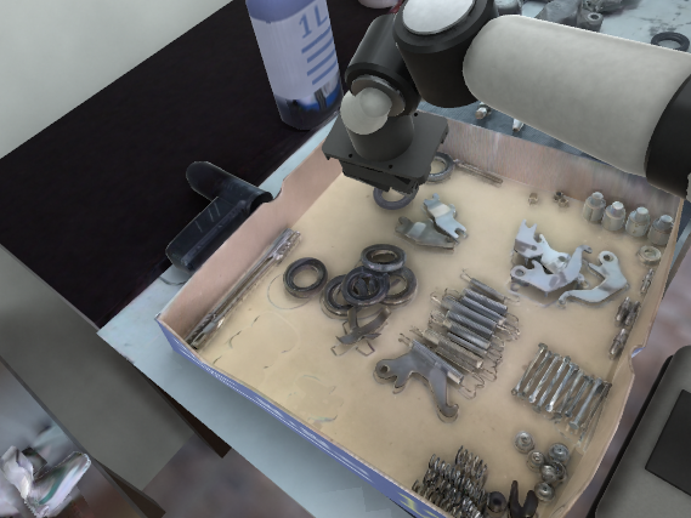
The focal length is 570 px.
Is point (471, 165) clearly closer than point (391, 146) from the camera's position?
No

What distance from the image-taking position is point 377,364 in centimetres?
49.5

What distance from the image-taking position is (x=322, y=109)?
27.87 inches

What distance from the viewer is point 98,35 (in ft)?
2.739

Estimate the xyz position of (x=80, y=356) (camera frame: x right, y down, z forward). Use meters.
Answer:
(-0.496, 0.182, 1.075)

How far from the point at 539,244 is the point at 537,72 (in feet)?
0.905

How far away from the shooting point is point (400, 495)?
40.6cm

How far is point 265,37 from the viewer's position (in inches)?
24.51

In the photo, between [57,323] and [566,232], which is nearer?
[566,232]

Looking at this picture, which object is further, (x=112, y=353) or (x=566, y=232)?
(x=112, y=353)

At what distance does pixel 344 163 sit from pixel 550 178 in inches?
8.73

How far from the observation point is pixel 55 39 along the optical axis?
0.789 m

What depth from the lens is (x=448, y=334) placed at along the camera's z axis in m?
0.503

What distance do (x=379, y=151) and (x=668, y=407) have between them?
1013 millimetres

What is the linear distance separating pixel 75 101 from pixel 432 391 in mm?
699

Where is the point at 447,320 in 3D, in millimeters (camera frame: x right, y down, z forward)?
(91, 55, 507)

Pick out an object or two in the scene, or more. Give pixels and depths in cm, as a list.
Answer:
- large black rubber seal (315, 265): 57.2 cm

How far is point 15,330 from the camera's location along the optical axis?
942 mm
